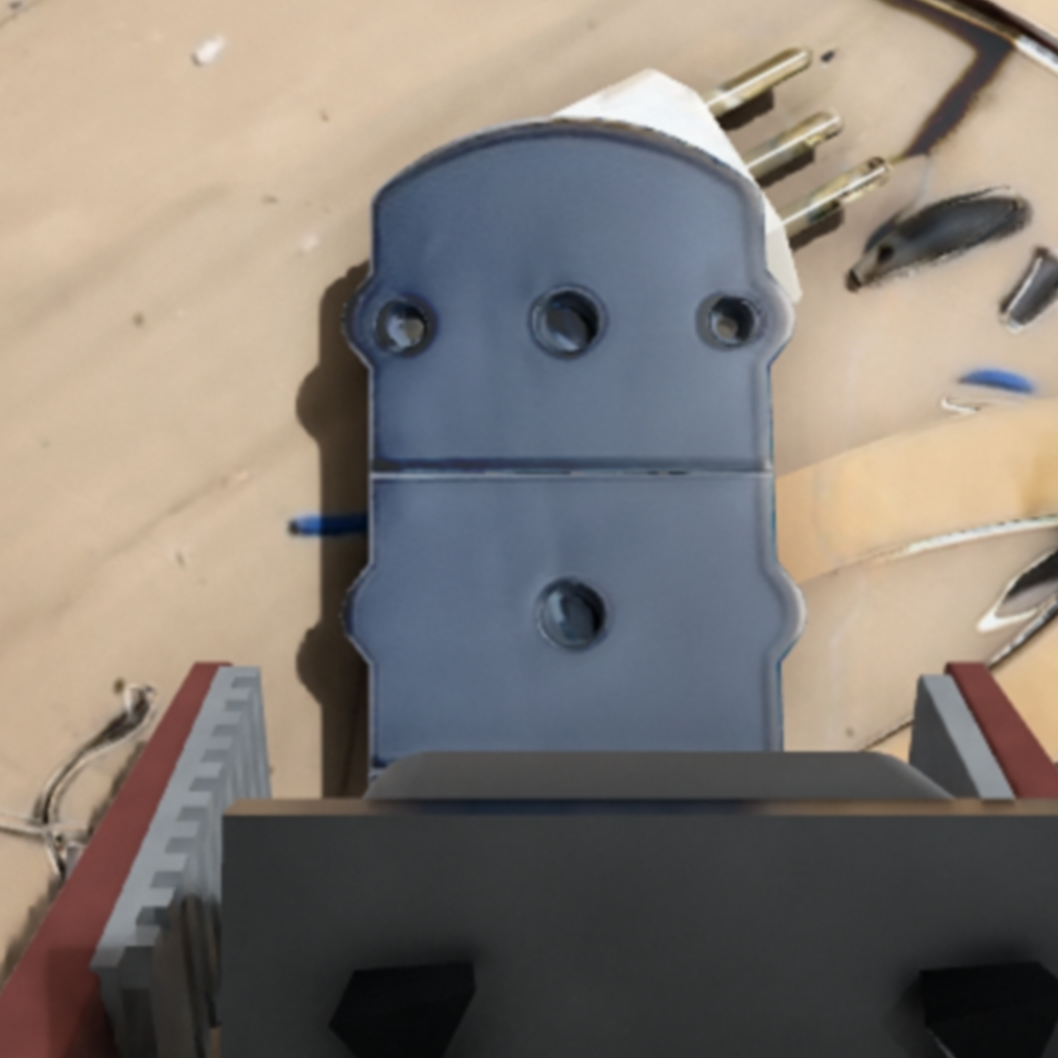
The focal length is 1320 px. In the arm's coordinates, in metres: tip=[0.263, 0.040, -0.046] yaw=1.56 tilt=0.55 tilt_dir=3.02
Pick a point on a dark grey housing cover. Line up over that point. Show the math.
Dark grey housing cover: at (494, 619)
Where the gripper would land: (576, 739)
Error right in the picture ≈ -0.010 m
Error up in the picture ≈ 0.014 m
Picture right, in the arm's axes = (cos(yaw), sin(yaw)) = (cos(1.56), sin(1.56)) = (0.011, 1.000)
Picture up, in the arm's axes = (-sin(yaw), cos(yaw)) = (-1.000, 0.011)
Move = error right × picture right + error up × picture up = -0.010 × (0.011, 1.000) + 0.014 × (-1.000, 0.011) = (-0.014, -0.010) m
New position = tip + move = (0.263, 0.040) + (-0.014, -0.010) = (0.249, 0.030) m
Length of the move = √((-0.014)² + (-0.010)²) = 0.017 m
Lined up before the move (within 0.02 m)? 0.017 < 0.02, so yes
